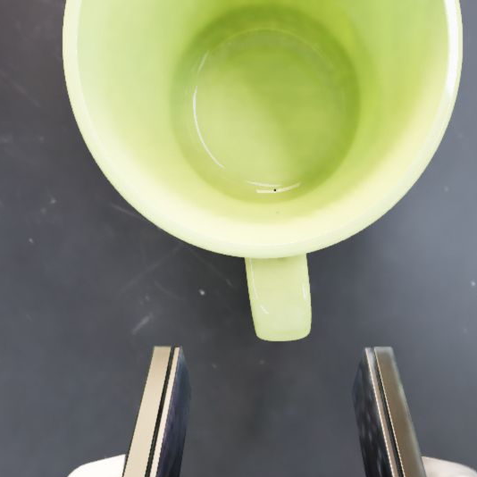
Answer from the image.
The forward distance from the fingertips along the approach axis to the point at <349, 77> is 4 inches.
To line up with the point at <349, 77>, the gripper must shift right.
